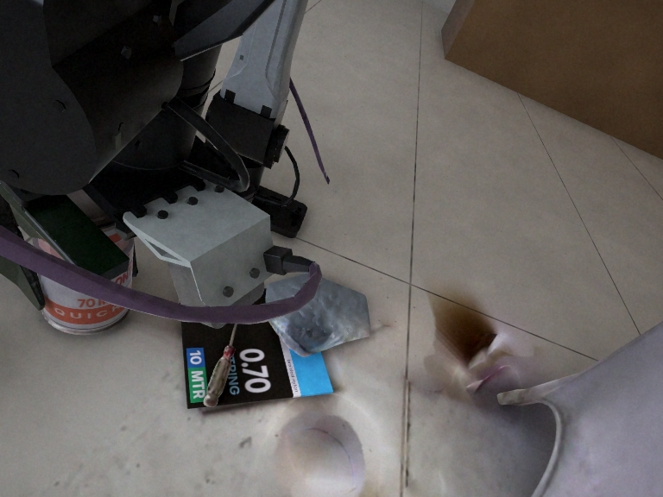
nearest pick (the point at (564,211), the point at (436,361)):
The point at (436,361)
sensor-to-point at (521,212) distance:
87.1 centimeters
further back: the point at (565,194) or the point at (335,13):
The point at (335,13)
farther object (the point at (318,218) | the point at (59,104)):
The point at (318,218)
